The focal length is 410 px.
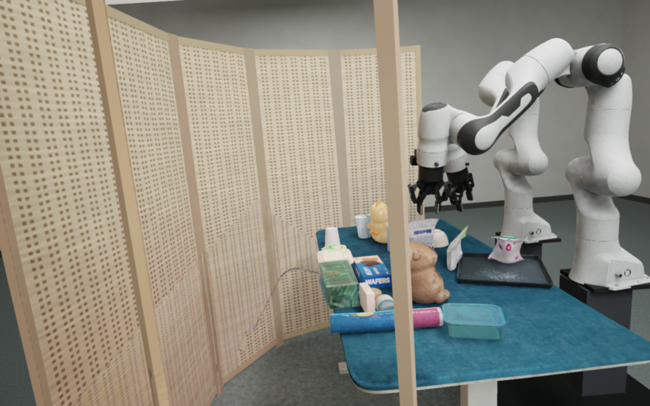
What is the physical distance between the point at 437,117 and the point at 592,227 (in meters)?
0.59

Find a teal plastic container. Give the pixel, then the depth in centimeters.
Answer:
(486, 332), 99.6 centimeters

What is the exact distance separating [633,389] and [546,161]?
100.9 cm

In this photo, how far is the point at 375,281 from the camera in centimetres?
136.1

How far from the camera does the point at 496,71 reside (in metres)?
1.51

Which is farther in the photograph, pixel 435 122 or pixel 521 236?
pixel 521 236

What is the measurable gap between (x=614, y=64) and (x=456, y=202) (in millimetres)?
606

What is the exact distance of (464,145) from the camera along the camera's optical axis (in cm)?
112.2

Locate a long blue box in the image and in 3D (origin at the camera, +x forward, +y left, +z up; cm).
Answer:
(363, 320), at (107.0, -10.2, -30.7)

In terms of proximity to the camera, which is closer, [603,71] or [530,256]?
[603,71]

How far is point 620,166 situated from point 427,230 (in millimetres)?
687

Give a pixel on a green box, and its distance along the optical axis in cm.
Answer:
(344,283), 123.4 cm

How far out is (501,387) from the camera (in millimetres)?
1749

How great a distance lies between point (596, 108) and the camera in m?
1.19

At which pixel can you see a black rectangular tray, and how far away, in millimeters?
(486, 274), 1405 millimeters

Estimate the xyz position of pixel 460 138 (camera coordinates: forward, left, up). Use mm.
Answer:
(1122, -373, 176)

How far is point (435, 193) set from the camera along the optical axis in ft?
4.19

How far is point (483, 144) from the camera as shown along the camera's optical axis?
43.45 inches

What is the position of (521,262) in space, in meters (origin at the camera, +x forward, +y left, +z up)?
(1.502, -0.722, -0.217)

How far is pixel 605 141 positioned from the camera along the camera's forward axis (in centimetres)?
117.6

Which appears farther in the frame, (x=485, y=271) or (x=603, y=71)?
(x=485, y=271)
